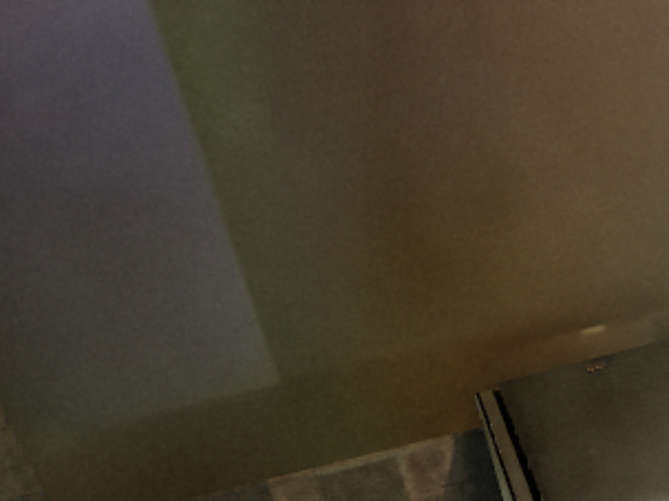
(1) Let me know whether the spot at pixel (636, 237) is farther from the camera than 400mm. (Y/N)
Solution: Y
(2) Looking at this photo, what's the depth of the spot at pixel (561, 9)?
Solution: 714mm
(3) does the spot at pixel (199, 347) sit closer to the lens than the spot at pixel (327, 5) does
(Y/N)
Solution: N
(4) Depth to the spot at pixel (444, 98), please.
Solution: 743mm
